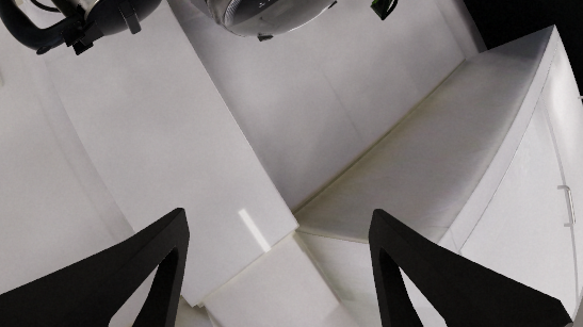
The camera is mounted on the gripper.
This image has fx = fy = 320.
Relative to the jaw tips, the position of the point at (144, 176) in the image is higher.
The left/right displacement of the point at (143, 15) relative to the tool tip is 15.6 cm left.
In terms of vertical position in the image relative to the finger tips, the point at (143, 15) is further up.
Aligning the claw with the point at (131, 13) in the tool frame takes 14.7 cm left and 6.2 cm up.
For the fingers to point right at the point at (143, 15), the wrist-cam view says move up.
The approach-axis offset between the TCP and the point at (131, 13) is 21.4 cm.
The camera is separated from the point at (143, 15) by 33.0 cm.
